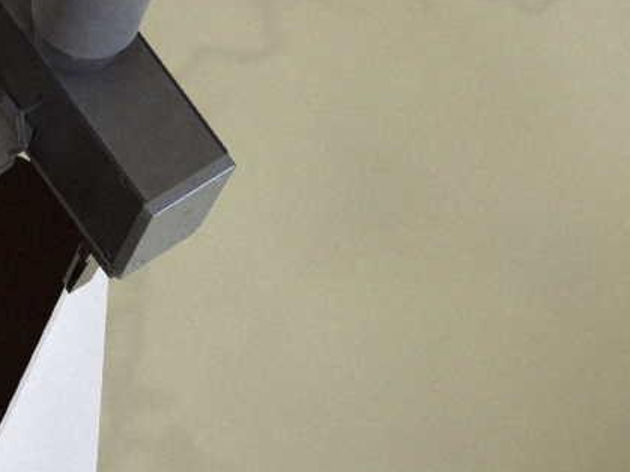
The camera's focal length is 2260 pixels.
The distance between the lens and the point at (23, 17) is 0.895 m.
In camera coordinates, the point at (155, 154) has a depth of 0.889 m.
The depth of the point at (130, 119) is 0.891 m.
The 3D distance between the point at (140, 44) and the point at (77, 205) comes to 0.079 m.
